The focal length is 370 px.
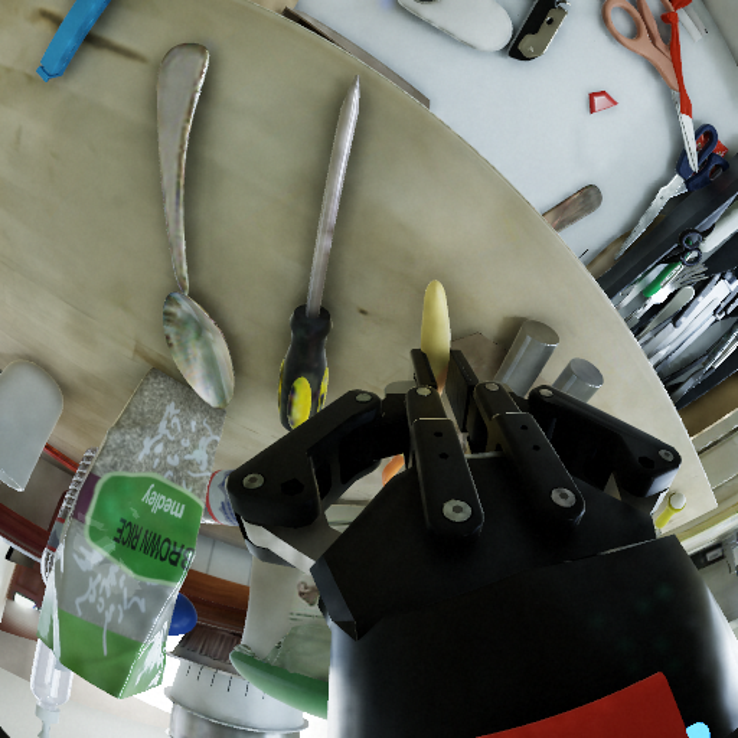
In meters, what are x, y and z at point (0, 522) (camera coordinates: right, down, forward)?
(-0.436, 0.182, 0.245)

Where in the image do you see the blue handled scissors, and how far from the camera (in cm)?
[701, 178], 23.2 cm

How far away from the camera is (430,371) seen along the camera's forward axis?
140 mm

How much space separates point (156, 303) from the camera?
185 mm

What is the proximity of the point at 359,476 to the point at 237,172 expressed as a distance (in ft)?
0.428

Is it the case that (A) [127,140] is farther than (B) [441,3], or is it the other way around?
(B) [441,3]

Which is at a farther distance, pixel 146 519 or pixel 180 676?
pixel 180 676

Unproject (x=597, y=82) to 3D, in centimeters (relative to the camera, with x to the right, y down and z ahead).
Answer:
(20.6, -25.7, 21.0)

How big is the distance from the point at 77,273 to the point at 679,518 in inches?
33.12

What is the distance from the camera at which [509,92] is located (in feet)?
0.775

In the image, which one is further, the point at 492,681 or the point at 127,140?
the point at 127,140

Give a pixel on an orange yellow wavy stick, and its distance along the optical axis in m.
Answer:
(436, 355), 0.155 m

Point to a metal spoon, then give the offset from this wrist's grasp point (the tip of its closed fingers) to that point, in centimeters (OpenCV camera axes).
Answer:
(186, 79), offset (-9.9, -11.0, -7.2)

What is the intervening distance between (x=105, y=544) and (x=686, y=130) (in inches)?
22.07

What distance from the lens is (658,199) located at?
0.265m

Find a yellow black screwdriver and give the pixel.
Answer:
[306, 343]

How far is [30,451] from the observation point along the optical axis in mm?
208

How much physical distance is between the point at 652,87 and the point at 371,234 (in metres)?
0.342

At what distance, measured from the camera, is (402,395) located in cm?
12.9

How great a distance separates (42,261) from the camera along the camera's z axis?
0.527 feet

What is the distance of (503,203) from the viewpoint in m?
0.136
